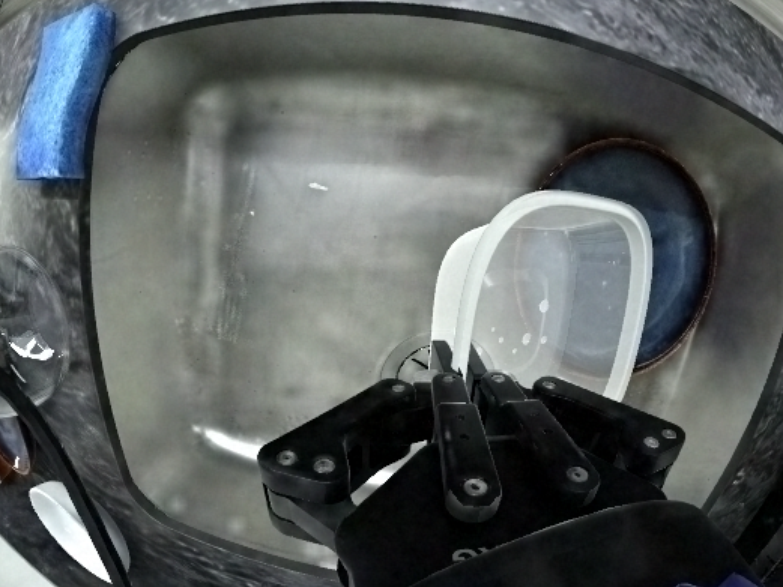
need to line the fingers up with the blue sponge at x=89, y=41, which way, left or right? Answer in a sentence.

That's left.

Ignoring left-right and up-down, how far ahead of the fingers along the gripper's pointing direction is the blue sponge at x=89, y=41? Tell me briefly.

Approximately 1.0 centimeters.

